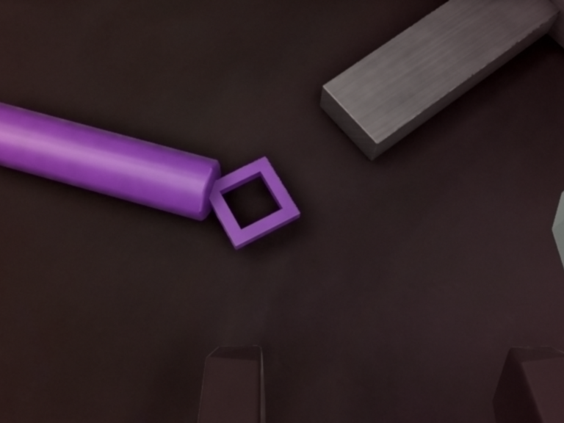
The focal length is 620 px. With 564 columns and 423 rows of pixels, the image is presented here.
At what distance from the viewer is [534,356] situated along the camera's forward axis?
0.309 feet

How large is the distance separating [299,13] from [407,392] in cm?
12.3

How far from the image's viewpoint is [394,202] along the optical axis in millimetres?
181

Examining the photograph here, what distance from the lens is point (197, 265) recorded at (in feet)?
0.56

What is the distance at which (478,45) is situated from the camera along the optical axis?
187mm

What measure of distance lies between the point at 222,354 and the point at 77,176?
9.3 centimetres

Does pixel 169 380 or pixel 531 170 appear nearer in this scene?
pixel 169 380

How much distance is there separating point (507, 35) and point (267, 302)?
107 millimetres

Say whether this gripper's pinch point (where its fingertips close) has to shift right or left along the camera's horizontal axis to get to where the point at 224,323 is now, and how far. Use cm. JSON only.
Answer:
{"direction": "left", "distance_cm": 3.2}

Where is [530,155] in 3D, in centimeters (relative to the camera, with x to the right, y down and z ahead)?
(7.4, -1.7, 18.7)

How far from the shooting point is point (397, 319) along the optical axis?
168 mm

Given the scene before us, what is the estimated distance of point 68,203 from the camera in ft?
0.58

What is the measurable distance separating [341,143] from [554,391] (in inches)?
4.34

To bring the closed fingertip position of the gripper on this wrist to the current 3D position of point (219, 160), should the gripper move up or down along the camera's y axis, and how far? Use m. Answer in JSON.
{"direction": "up", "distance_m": 0.042}

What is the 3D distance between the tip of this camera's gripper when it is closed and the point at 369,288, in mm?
71

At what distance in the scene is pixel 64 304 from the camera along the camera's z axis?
0.17m

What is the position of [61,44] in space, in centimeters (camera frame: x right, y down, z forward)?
(-7.1, -5.3, 19.8)

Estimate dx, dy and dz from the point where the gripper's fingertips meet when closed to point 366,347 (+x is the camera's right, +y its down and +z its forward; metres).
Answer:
(0.006, 0.009, 0.064)

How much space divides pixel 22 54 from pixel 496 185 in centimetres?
15.2

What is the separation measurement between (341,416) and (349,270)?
0.126 feet

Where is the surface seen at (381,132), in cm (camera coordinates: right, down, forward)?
(2.8, -2.2, 17.5)

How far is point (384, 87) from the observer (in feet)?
0.59

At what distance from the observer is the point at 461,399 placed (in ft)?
0.53

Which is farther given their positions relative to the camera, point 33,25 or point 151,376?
point 33,25
